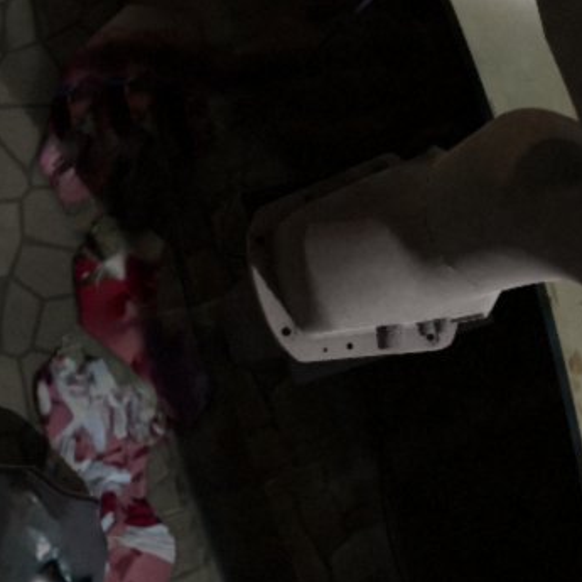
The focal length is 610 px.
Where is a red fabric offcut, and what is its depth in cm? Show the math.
Pixel: (134, 289)
Edges: (105, 216), (159, 409)
Span in the image = √((159 − 105)² + (409 − 216)²) = 200 px
True span ≈ 46.0 cm
Distance from the camera = focal length × true span ÷ span in the image = 610 × 46.0 ÷ 200 = 140.3 cm
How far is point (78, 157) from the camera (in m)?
1.31
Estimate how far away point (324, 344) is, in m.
0.52
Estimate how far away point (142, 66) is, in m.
1.30
